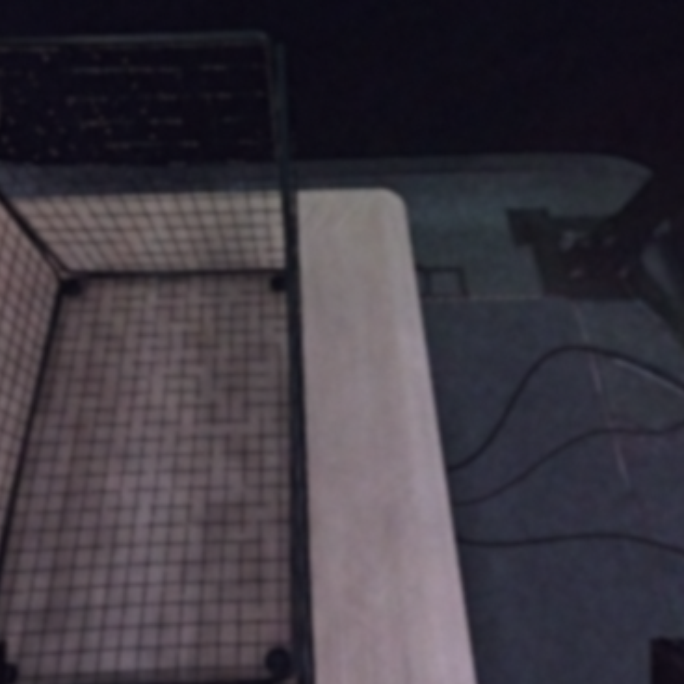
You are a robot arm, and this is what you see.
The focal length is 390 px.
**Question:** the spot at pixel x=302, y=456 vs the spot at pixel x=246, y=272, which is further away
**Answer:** spot at pixel x=246, y=272

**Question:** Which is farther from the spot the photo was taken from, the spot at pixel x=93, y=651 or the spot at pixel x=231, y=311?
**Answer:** spot at pixel x=231, y=311

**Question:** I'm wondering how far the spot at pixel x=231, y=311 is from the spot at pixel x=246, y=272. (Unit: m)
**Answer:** 0.042

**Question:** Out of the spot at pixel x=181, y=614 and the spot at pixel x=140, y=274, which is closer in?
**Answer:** spot at pixel x=181, y=614

